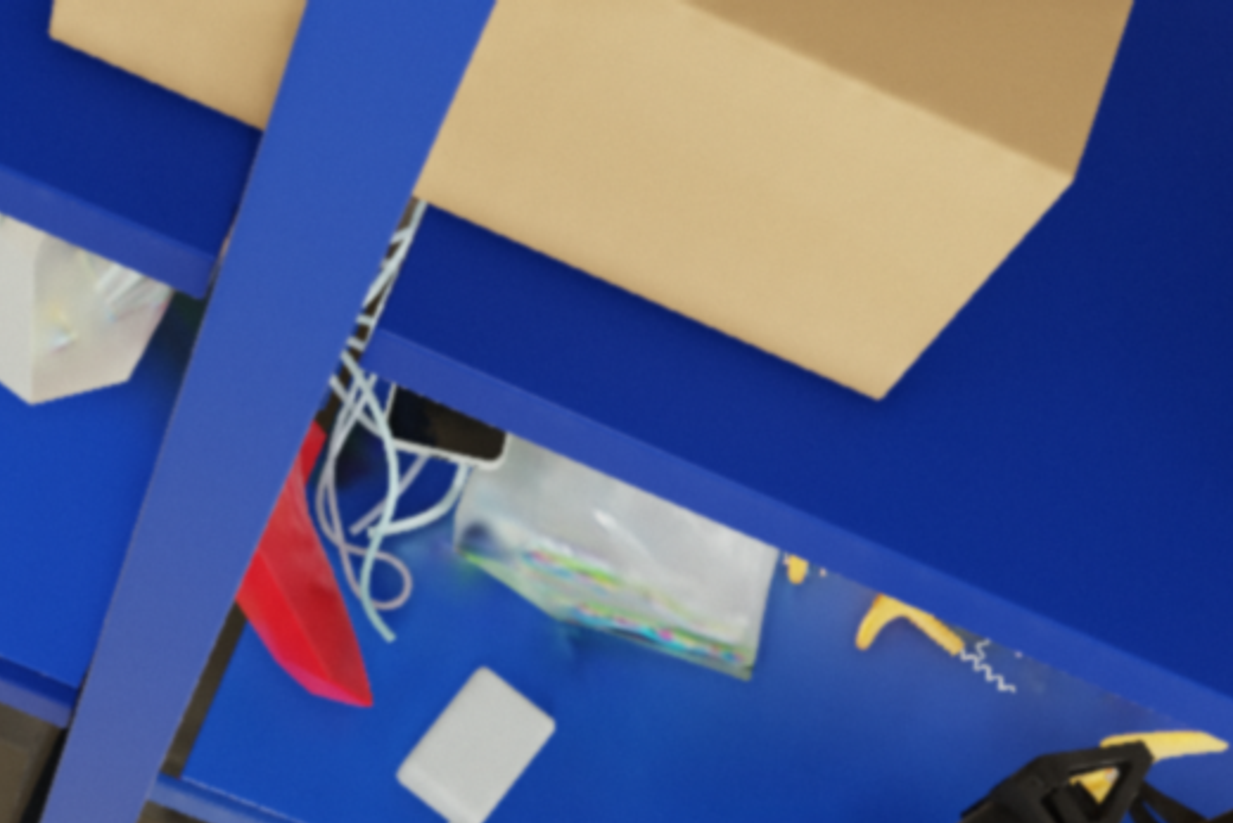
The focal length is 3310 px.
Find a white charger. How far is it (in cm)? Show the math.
Pixel: (463, 760)
Edge pixels: (431, 806), (519, 695)
Size in the image = √((519 − 431)² + (806 − 695)²) = 142 px
Real size ≈ 8.6 cm
Distance = focal length × real size / size in the image = 3310 × 8.6 / 142 = 200.5 cm
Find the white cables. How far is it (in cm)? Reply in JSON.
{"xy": [371, 399], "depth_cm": 200.0}
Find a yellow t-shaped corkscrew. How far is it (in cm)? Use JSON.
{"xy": [1182, 741], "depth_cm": 199.8}
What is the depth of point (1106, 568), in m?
1.405
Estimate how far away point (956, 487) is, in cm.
140.0
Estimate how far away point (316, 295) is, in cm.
125.5
